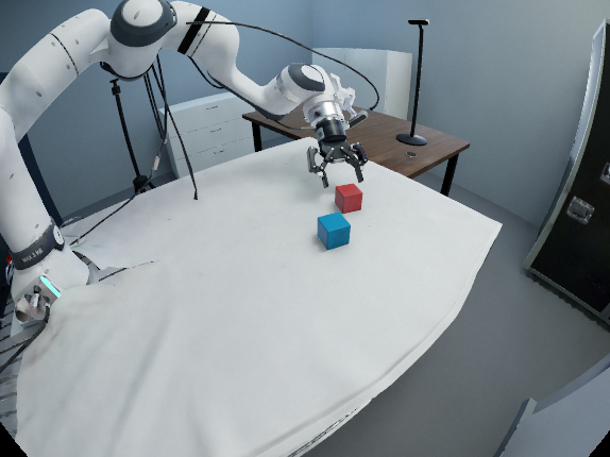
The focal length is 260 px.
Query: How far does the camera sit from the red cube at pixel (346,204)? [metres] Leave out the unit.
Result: 0.588
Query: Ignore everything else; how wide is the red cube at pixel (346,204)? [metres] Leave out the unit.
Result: 0.068
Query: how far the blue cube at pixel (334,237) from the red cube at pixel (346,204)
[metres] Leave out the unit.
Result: 0.126
